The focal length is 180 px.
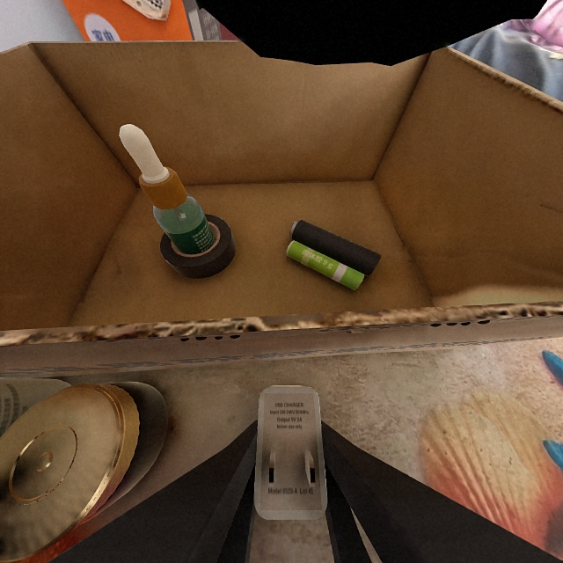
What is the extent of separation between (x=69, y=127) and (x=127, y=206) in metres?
0.067

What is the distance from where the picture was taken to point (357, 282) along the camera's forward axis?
5.53 inches

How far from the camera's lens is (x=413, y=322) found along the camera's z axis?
3.2 centimetres

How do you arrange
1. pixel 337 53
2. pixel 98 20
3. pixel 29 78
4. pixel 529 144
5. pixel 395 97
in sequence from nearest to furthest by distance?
pixel 337 53
pixel 529 144
pixel 29 78
pixel 395 97
pixel 98 20

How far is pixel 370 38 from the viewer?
1.2 centimetres

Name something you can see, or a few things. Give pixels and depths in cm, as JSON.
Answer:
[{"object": "jar", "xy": [149, 436], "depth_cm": 9.3}, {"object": "green dropper bottle", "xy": [178, 224], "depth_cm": 12.1}, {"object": "black tape roll", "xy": [219, 257], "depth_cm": 14.5}]

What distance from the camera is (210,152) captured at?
0.615 feet

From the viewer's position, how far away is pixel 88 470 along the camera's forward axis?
0.071 metres

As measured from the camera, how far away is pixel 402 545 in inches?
1.10

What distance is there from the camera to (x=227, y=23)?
0.011 m

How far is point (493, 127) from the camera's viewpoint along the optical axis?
101mm

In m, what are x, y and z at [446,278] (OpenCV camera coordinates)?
(0.122, -0.002, 0.134)

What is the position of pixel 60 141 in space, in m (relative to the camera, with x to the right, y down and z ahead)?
(-0.167, -0.106, 0.137)

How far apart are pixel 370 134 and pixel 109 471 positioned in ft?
0.972

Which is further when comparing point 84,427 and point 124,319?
point 124,319

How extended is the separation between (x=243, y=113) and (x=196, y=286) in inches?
6.30

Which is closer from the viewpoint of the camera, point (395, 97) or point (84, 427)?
point (84, 427)

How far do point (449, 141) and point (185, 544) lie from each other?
213 mm
